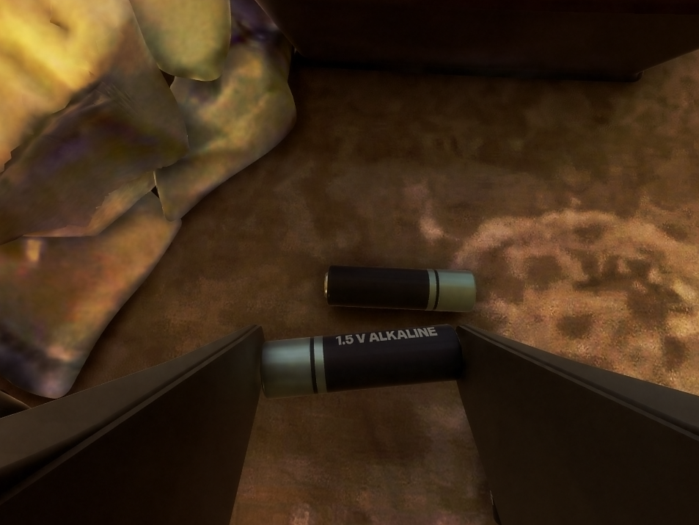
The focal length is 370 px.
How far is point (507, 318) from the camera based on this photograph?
0.444 ft

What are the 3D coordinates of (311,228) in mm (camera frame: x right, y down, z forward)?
(-15, -13, 140)

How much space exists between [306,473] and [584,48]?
0.172 meters

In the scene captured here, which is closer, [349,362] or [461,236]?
[349,362]

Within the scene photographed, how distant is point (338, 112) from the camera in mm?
149

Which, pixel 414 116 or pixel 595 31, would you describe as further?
pixel 414 116

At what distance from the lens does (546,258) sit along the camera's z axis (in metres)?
0.140

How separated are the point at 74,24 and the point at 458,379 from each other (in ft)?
0.359

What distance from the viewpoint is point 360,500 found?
0.405 ft

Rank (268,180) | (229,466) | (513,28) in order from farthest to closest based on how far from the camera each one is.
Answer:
(268,180), (513,28), (229,466)

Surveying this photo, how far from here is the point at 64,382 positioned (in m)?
0.122

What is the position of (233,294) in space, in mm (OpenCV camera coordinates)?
(-42, 12, 135)

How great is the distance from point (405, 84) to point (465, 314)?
0.094 meters

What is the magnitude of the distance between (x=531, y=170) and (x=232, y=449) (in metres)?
0.138

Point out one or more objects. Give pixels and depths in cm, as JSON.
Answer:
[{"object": "battery", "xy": [279, 380], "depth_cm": 8.8}]

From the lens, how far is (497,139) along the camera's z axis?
5.83 inches

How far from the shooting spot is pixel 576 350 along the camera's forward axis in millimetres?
134

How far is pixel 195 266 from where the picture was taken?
13.6cm
